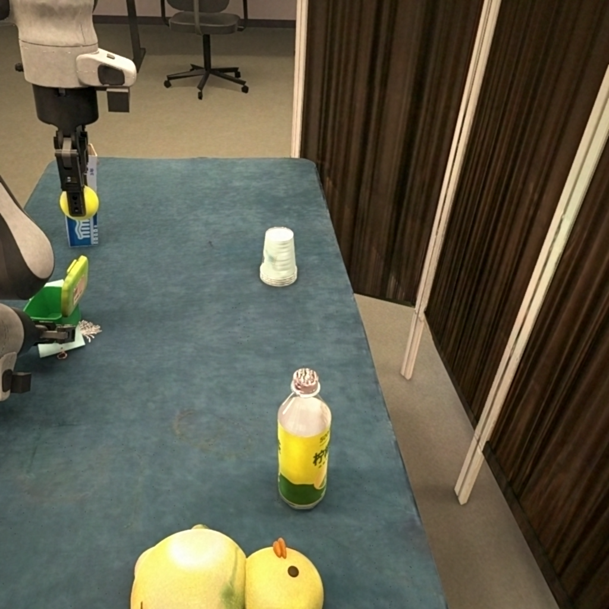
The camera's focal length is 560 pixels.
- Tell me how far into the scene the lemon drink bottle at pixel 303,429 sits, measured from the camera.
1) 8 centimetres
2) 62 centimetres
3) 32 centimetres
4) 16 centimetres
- 2)
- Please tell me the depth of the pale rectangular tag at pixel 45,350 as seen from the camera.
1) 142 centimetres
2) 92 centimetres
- 2)
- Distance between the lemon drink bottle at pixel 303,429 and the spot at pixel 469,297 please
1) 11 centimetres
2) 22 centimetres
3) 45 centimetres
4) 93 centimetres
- 4)
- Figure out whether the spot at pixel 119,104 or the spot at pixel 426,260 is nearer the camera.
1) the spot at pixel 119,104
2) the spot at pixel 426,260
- 1)
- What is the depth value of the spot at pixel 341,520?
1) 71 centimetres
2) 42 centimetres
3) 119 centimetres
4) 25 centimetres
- 1)
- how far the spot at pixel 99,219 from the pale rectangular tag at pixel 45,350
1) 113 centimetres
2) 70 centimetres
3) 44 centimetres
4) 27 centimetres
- 3)
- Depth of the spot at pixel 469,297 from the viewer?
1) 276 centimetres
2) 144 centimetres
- 2)
